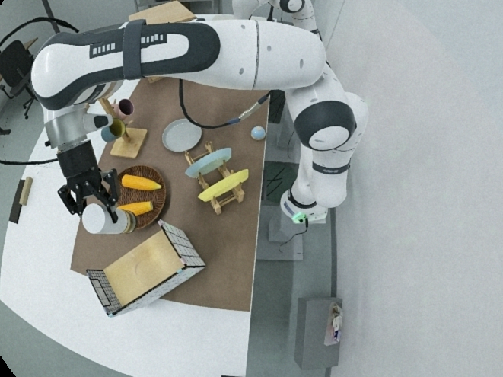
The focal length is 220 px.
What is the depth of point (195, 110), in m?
1.007
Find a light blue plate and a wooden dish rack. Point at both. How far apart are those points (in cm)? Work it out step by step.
Light blue plate: at (224, 154), depth ≈ 70.0 cm
Wooden dish rack: at (240, 197), depth ≈ 79.0 cm
Gap across the image ≈ 15.4 cm
Depth gap = 79.0 − 70.0 = 9.0 cm
Distance = √(gap across the image² + depth gap²) = √(15.4² + 9.0²) = 17.8 cm
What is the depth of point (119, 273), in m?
0.530
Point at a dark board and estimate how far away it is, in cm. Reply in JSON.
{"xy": [17, 208], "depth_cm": 64.0}
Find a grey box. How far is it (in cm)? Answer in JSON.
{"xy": [322, 345], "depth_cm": 106.2}
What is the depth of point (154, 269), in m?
0.556
